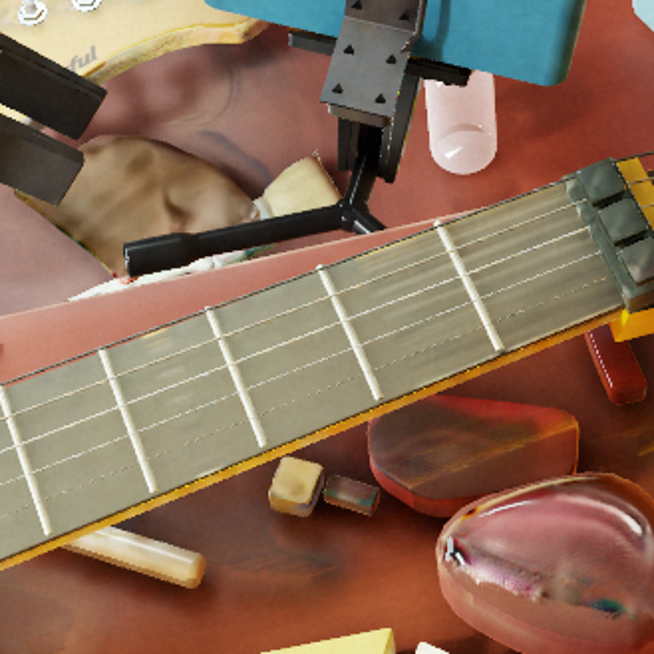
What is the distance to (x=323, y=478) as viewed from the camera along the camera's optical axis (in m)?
0.623

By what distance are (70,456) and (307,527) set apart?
0.086 meters

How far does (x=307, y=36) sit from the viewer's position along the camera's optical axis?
0.822 meters

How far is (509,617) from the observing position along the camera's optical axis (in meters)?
0.575

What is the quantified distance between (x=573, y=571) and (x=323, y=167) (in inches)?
17.77

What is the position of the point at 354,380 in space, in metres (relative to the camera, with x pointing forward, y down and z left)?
(0.571, 0.014, -0.007)

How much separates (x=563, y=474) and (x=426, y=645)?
0.065m

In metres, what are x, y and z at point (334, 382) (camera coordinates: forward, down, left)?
(0.571, 0.014, -0.002)

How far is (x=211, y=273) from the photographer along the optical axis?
66.8cm

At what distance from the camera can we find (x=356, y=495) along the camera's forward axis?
61.8cm

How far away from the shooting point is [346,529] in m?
0.622

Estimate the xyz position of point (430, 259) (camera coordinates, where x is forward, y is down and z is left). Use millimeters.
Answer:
(583, -18, -28)

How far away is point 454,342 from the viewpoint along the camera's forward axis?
1.880 feet

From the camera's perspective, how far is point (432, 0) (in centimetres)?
78.4

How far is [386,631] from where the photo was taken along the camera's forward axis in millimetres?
588
